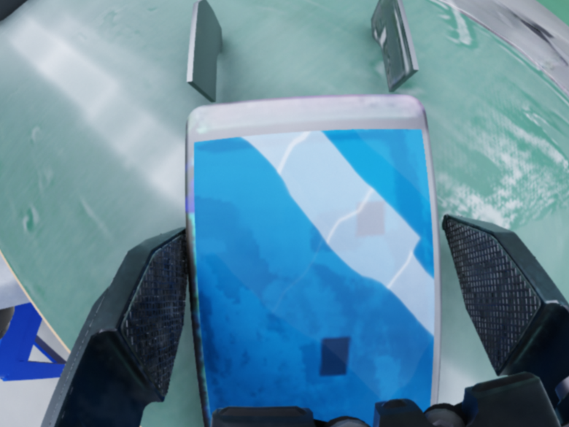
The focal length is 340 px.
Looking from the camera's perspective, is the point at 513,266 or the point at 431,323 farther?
the point at 431,323

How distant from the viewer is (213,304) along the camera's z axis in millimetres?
94

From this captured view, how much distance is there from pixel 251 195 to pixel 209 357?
50 mm

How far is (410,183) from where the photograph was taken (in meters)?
0.094

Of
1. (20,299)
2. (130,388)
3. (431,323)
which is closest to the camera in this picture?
(130,388)

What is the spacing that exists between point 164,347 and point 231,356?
25mm

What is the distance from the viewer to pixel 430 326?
0.090 m

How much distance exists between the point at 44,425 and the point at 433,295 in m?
0.102

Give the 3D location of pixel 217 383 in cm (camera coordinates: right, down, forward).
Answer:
(-2.0, 5.1, 9.2)

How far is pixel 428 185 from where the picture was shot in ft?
0.313

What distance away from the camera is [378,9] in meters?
0.129

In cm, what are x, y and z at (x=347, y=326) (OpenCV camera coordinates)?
(1.8, 3.2, 9.1)

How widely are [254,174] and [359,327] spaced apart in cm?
5.3

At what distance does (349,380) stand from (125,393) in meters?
0.062

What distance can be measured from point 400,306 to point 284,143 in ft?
0.190

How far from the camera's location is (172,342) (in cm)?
8.1

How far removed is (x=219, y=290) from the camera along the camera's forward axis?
9.4cm

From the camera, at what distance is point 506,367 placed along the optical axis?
0.214ft

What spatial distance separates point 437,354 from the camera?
9.1cm

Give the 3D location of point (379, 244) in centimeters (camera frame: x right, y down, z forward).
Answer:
(2.7, 0.9, 9.3)

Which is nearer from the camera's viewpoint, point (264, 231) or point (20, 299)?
point (264, 231)

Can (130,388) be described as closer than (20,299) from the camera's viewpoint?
Yes

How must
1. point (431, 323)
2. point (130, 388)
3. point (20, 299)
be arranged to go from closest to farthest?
point (130, 388)
point (431, 323)
point (20, 299)
